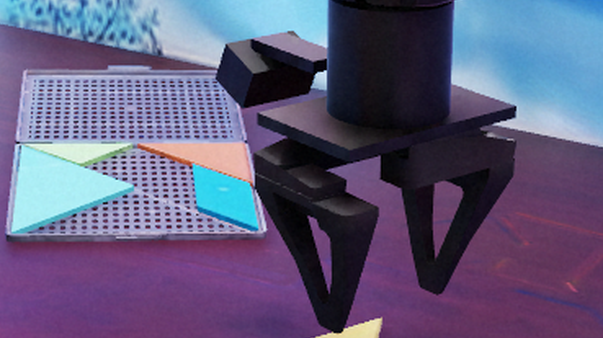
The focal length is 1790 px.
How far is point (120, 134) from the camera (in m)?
1.170
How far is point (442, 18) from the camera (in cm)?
79.2
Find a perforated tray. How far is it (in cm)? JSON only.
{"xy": [172, 234], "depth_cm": 102.1}
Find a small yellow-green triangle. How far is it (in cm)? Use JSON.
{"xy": [102, 151], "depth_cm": 113.1}
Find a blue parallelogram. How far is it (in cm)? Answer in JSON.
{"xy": [227, 201], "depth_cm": 106.8}
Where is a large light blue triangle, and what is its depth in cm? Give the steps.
Position in the image: (41, 195)
Endpoints: (16, 189), (110, 200)
Apparent size = √((110 − 16)² + (200 − 189)²) = 95 px
Real size ≈ 5.6 cm
Distance from the camera = focal length × real size / apparent size = 1790 × 5.6 / 95 = 105.5 cm
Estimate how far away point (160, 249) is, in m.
1.012
